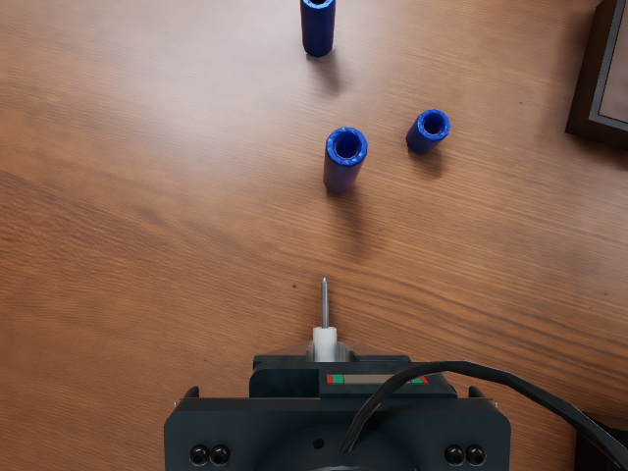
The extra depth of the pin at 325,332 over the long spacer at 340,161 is 30 mm.
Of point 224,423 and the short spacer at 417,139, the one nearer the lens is point 224,423.
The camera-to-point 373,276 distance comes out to 204 mm.
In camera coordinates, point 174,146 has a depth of 215 mm.
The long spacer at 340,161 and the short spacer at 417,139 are 74 mm apart.
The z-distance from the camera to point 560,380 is 195 mm.
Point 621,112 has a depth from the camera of 193 mm.
